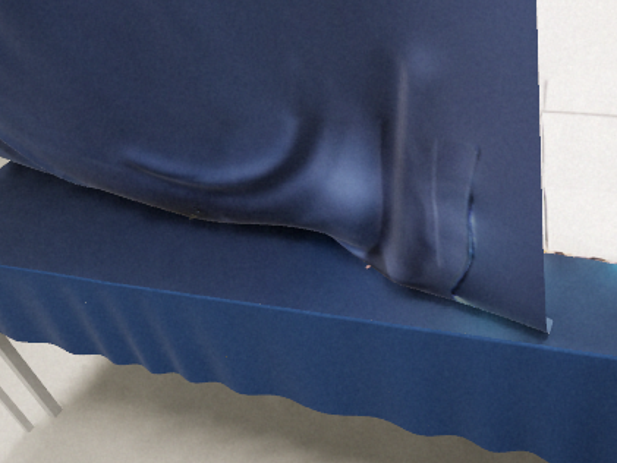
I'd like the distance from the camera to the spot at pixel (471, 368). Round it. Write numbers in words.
Ninety-five centimetres
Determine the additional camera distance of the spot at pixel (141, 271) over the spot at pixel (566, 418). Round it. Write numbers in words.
Thirty-four centimetres
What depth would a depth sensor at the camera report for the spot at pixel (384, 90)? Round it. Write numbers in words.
Eighty-three centimetres
